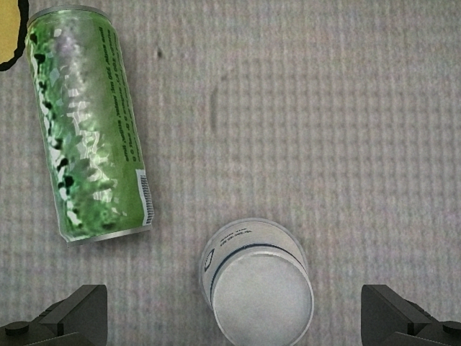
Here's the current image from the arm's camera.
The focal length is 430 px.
I'm about to grab the green can at <77, 130>. How wide is it?
(A) 3.7cm (B) 5.5cm (C) 1.7cm (D) 2.5cm
B
What is the direct line distance between the white cup at <238, 285> and the green can at <77, 130>?
(A) 12.5cm (B) 27.3cm
A
Length of the green can at <77, 130> (longest side)?
(A) 13.9cm (B) 28.2cm
A
